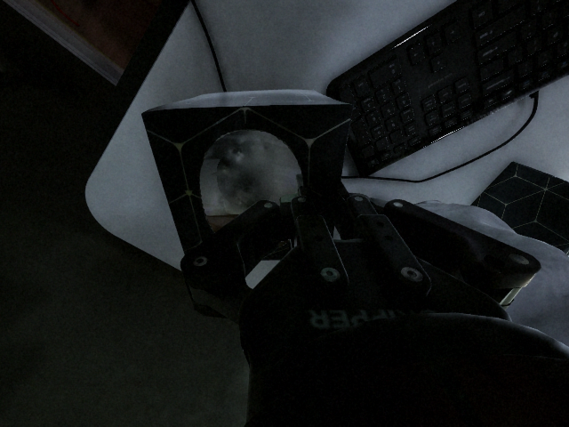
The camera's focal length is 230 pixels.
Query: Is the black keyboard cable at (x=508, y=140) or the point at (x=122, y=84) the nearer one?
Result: The point at (x=122, y=84)
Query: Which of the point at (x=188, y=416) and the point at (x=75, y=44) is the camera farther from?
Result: The point at (x=75, y=44)
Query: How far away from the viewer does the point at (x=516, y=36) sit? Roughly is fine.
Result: Around 27 centimetres
